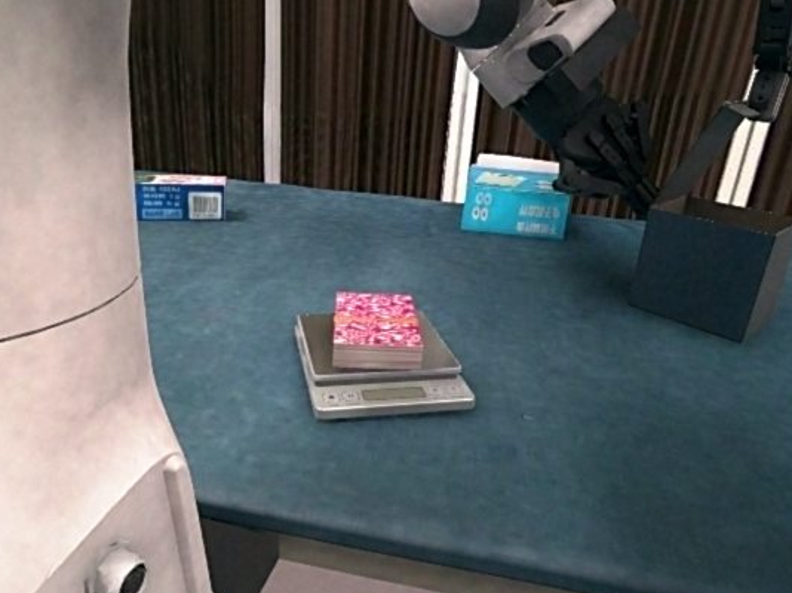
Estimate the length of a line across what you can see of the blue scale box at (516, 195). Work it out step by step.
True size ~ 12.9 cm
Edges: (466, 191), (569, 201)
Apparent size = sqrt((569 - 466)**2 + (201 - 191)**2) = 103 px
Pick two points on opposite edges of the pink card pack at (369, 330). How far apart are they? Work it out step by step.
True size ~ 5.9 cm
Edges: (333, 329), (419, 333)
Apparent size = sqrt((419 - 333)**2 + (333 - 329)**2) = 86 px
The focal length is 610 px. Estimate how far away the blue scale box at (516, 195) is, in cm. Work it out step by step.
Depth = focal length * true size / apparent size = 610 * 12.9 / 103 = 76.4 cm
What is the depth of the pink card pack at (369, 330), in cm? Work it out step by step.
Depth = focal length * true size / apparent size = 610 * 5.9 / 86 = 41.8 cm
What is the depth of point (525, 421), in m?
0.393
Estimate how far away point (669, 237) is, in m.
0.543
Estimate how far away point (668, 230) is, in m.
0.543
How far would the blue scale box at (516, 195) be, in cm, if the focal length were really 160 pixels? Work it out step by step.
Depth = focal length * true size / apparent size = 160 * 12.9 / 103 = 20.0 cm
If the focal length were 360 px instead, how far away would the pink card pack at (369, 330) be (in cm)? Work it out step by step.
Depth = focal length * true size / apparent size = 360 * 5.9 / 86 = 24.7 cm
